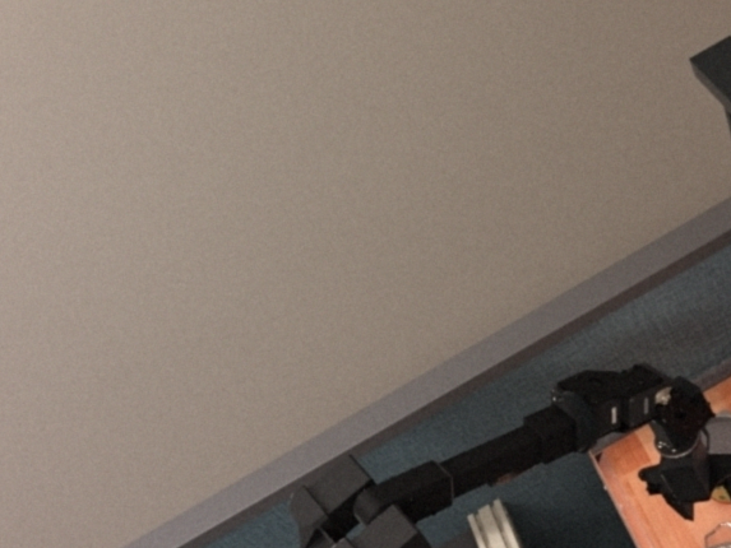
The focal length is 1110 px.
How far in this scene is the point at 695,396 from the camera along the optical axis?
88.4cm

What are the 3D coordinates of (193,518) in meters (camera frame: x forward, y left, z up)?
(1.117, 0.170, -0.243)

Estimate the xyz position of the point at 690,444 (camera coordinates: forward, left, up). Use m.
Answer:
(0.895, -0.270, -0.141)

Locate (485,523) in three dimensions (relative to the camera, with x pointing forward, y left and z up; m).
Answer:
(1.174, -0.128, -0.267)

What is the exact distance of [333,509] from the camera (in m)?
0.781

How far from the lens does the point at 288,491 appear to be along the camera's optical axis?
3.586ft

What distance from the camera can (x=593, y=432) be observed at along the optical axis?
0.824 m

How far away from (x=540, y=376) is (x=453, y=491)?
32.2 centimetres

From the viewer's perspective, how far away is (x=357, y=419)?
1098mm

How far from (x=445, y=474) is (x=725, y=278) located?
439 mm

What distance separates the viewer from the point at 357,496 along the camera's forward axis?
786 millimetres

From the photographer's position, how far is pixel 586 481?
3.960ft

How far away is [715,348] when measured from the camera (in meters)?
1.131

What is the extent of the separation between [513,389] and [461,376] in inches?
2.40

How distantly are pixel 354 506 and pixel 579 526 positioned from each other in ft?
1.810

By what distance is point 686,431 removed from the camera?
2.892 feet

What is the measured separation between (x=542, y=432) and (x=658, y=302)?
1.026ft
